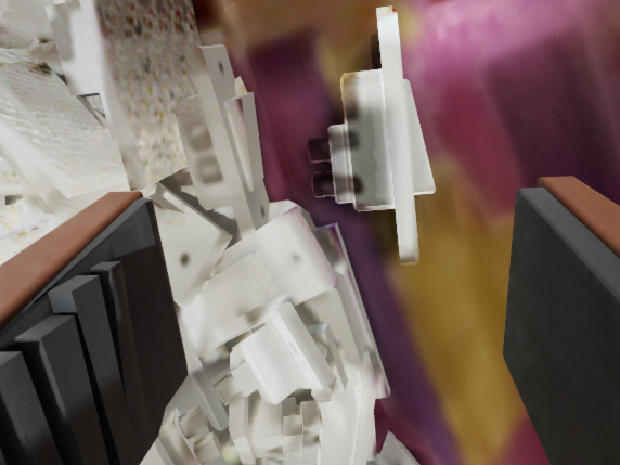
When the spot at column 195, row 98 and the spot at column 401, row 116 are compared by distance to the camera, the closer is the spot at column 401, row 116.
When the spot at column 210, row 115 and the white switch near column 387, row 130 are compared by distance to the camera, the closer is the white switch near column 387, row 130.
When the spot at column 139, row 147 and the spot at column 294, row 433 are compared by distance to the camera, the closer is the spot at column 139, row 147.
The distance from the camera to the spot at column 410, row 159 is 102 millimeters.
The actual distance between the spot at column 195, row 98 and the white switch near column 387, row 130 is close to 55 millimeters.
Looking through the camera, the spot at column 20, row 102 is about 117 millimeters away.
